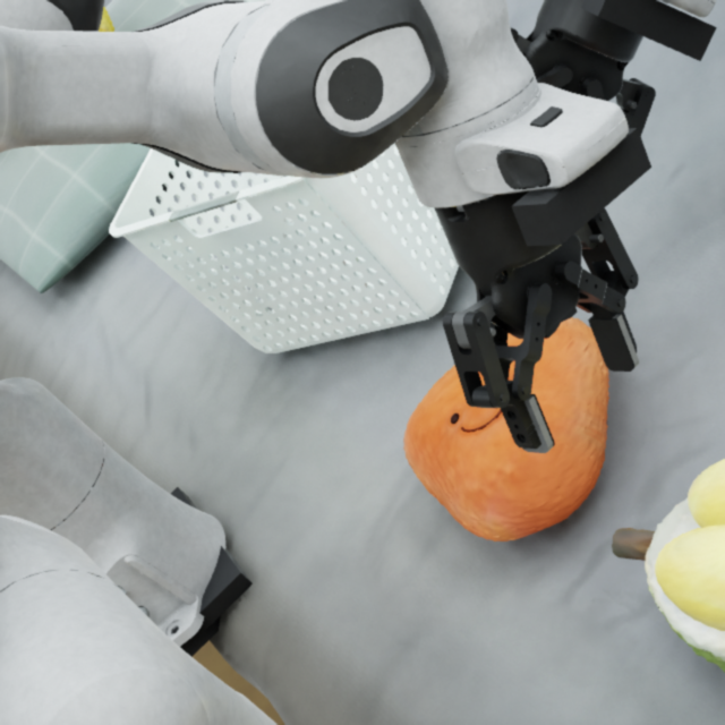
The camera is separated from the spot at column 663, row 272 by 1.46 m.
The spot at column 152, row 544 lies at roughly 1.50 m from the camera.
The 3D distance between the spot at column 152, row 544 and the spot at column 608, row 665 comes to 0.44 m.
